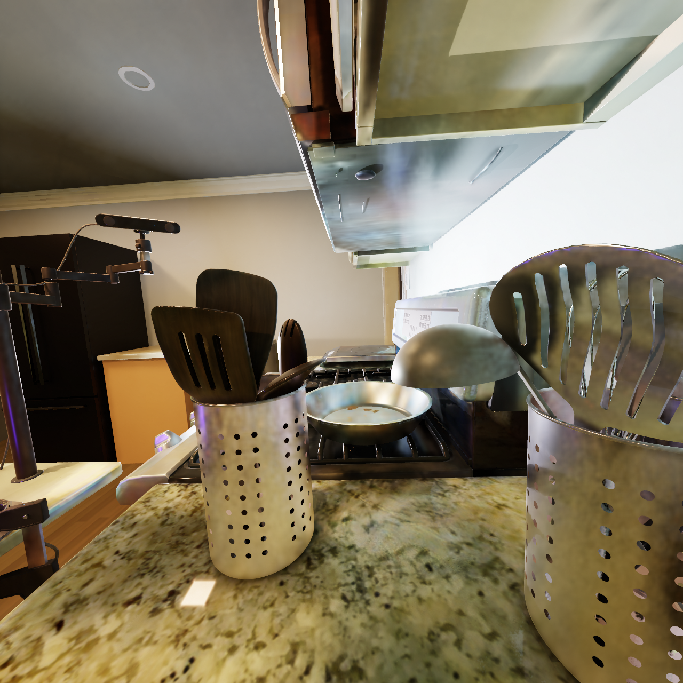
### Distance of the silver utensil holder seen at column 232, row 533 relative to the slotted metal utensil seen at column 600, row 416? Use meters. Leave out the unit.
0.309

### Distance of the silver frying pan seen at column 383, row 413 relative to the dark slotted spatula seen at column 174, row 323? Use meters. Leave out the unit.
0.491

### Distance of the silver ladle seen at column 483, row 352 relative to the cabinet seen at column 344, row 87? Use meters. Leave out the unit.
0.327

